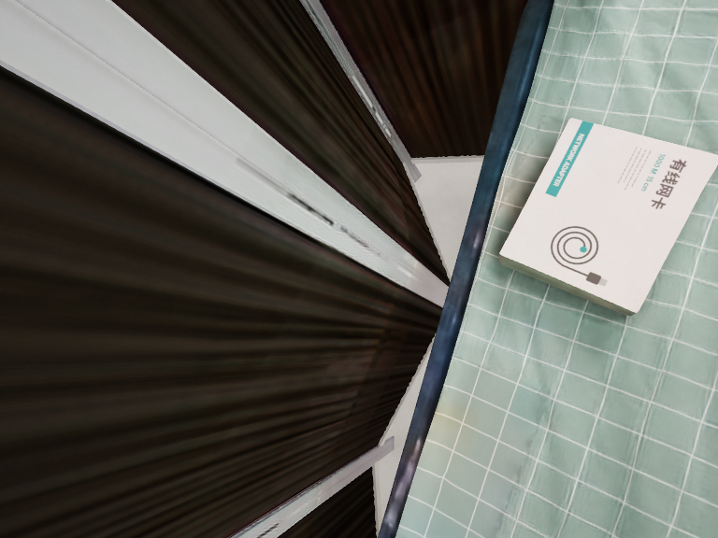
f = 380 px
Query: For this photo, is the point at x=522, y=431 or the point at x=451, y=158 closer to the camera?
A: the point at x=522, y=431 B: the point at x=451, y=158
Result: A: the point at x=522, y=431
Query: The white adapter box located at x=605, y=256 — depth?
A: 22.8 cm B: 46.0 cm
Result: B: 46.0 cm
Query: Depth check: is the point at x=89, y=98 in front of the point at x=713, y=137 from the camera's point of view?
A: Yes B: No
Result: A: Yes
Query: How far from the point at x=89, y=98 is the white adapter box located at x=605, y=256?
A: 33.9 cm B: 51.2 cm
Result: B: 51.2 cm
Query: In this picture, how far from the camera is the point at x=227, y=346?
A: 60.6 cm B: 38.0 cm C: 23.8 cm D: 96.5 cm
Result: B: 38.0 cm
